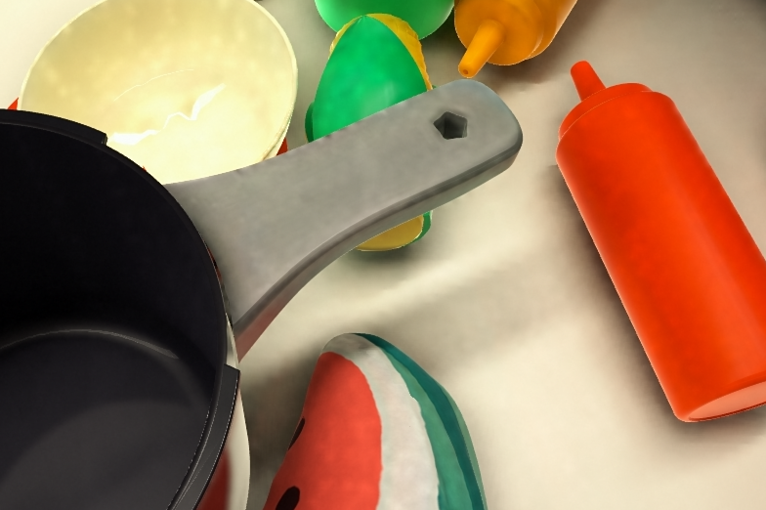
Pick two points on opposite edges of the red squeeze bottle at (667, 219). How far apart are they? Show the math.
Physical span ~ 9.6 cm
Endpoints: (604, 85), (755, 407)
Apparent span = sqrt((755 - 604)**2 + (407 - 85)**2) = 356 px
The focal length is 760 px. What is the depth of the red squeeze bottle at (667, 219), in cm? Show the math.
Depth = focal length * physical span / apparent span = 760 * 9.6 / 356 = 20.5 cm
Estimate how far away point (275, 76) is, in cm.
23.2
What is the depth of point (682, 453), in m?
0.203
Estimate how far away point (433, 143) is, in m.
0.157
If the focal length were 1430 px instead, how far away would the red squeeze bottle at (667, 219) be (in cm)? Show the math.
Depth = focal length * physical span / apparent span = 1430 * 9.6 / 356 = 38.6 cm
